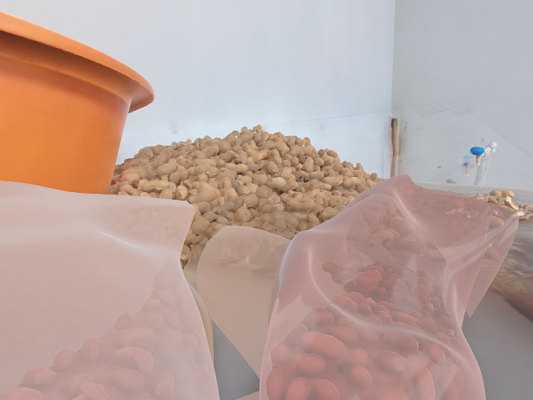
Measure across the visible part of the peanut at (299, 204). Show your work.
Actual span ≈ 3.4 cm
Edge pixels: (287, 204), (315, 204)
Apparent span = 315 - 287 = 28 px
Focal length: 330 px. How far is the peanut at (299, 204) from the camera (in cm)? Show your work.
Distance from the camera = focal length * actual span / apparent span = 330 * 3.4 / 28 = 40.1 cm
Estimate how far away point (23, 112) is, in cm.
26.2
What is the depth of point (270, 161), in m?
0.59
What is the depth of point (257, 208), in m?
0.43
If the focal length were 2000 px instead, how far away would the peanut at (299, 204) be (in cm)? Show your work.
Distance from the camera = focal length * actual span / apparent span = 2000 * 3.4 / 28 = 242.9 cm
